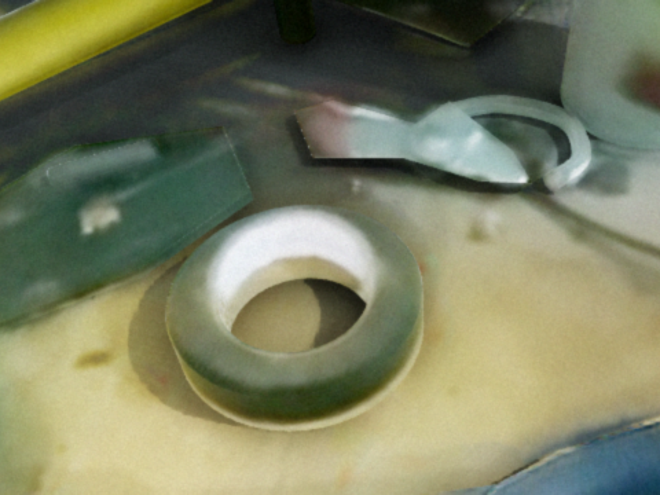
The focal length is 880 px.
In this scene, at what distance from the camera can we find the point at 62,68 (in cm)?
27.9

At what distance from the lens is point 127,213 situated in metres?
0.273

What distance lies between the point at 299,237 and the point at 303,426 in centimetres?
5.3

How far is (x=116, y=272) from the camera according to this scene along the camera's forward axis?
258mm

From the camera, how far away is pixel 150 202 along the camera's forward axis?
0.276 metres

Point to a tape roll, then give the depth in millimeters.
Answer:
[289, 233], 245 millimeters

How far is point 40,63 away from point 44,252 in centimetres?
5.8

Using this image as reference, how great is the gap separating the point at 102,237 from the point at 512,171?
0.126 m

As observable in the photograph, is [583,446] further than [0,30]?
No

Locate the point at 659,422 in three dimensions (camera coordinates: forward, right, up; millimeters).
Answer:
(206, 78, -42)

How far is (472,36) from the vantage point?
312mm

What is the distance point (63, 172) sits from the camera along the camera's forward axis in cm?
28.0

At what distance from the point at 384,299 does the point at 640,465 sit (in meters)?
0.073

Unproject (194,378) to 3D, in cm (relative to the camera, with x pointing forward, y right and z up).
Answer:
(22.3, -3.4, -3.3)

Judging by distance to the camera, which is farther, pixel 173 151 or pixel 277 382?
pixel 173 151

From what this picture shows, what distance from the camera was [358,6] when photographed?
1.033 feet

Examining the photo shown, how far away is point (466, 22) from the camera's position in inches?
12.24
